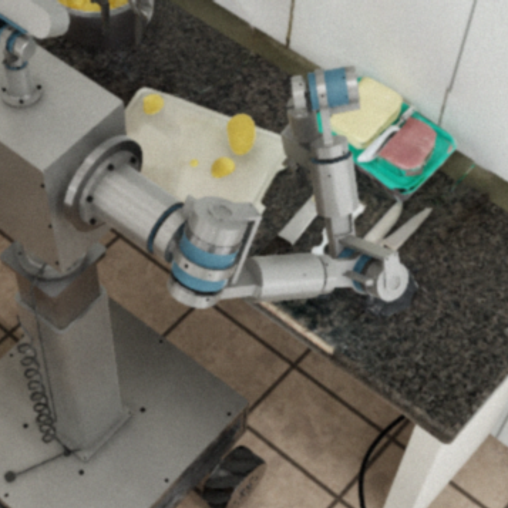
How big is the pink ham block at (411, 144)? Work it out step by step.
Physical size ≈ 12.2 cm
Edge pixels: (395, 172), (424, 122)
Apparent size = √((424 − 395)² + (172 − 122)²) = 58 px
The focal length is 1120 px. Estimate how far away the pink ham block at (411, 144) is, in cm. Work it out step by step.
Depth = focal length × physical size ÷ apparent size = 1120 × 12.2 ÷ 58 = 235.6 cm
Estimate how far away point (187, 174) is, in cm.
233.5
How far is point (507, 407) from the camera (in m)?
2.876
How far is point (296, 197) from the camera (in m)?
2.304
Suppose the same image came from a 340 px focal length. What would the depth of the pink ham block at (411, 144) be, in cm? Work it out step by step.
Depth = focal length × physical size ÷ apparent size = 340 × 12.2 ÷ 58 = 71.5 cm
